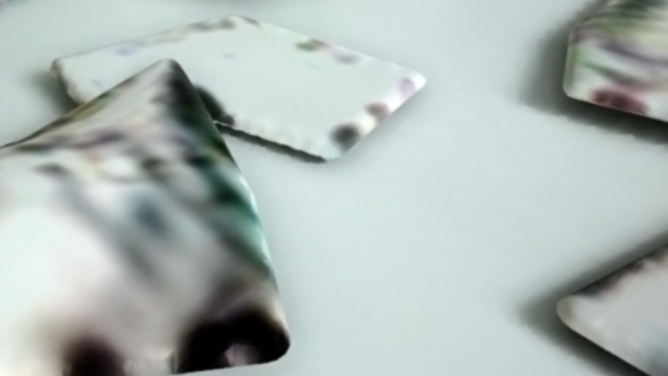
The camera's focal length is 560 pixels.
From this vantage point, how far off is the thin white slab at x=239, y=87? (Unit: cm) 16.2 centimeters.
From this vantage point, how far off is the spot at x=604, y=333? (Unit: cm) 11.6 centimeters.
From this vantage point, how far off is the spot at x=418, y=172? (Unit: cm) 15.4 centimeters.
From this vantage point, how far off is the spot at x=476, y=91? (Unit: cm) 18.3 centimeters.
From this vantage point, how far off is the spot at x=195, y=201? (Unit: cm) 10.8 centimeters.
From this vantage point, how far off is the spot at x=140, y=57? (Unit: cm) 16.6 centimeters.
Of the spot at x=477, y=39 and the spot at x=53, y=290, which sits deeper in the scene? The spot at x=477, y=39.
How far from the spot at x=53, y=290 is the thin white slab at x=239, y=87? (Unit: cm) 9.3 centimeters.
